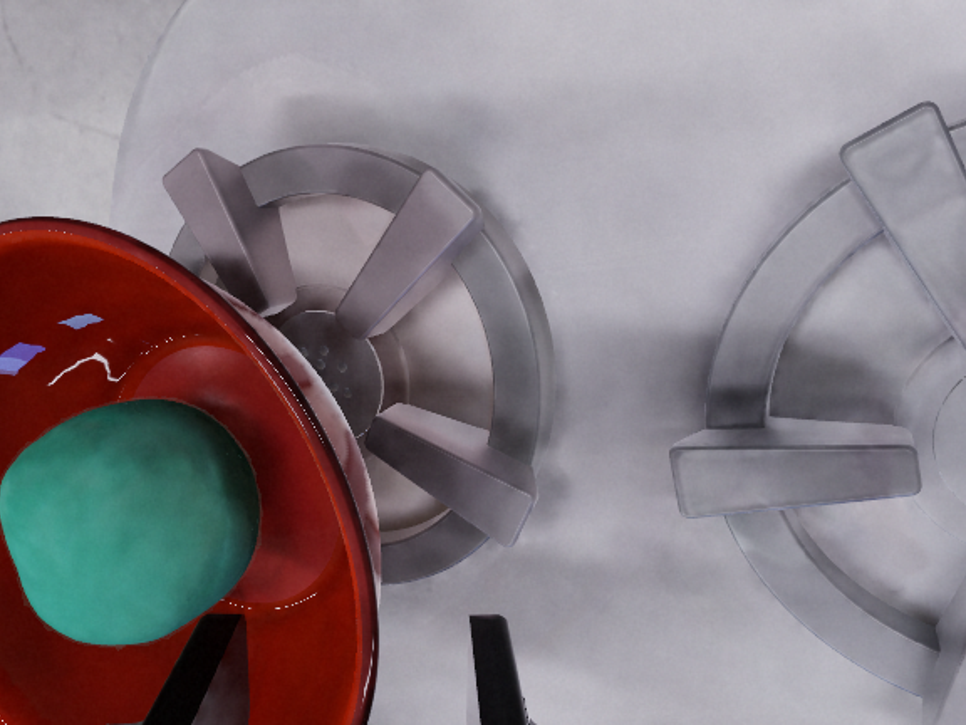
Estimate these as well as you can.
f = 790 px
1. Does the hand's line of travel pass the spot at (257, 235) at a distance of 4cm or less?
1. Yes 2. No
2.
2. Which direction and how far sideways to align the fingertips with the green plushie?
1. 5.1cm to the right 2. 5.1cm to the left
2.
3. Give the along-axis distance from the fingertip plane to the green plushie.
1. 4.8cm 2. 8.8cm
1.
